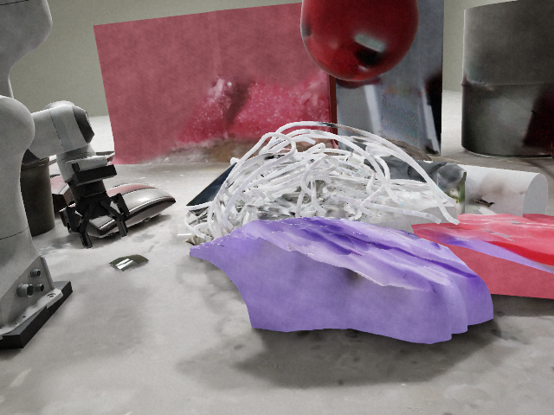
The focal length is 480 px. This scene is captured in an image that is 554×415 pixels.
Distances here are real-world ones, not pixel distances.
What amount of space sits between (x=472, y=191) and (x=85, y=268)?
0.917 meters

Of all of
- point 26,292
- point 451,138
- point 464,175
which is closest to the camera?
point 26,292

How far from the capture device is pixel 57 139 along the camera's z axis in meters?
1.002

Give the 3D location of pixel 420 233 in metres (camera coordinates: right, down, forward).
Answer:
(0.259, 0.046, 0.862)

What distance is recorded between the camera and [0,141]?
2.484ft

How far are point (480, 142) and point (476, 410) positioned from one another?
4.963 ft

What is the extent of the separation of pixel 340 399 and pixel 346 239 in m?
0.261

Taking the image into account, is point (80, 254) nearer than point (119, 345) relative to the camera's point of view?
No

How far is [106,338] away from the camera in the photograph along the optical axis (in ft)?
2.638

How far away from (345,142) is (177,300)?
0.459m

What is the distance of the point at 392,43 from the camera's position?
168.0 cm

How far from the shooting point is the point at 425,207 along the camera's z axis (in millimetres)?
913

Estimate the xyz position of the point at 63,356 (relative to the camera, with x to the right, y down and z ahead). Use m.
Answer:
(-0.340, 0.238, 0.762)

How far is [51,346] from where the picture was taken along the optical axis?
31.27 inches

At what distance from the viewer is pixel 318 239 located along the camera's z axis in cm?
77.6

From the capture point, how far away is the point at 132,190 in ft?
4.651

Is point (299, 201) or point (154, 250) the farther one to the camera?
point (154, 250)
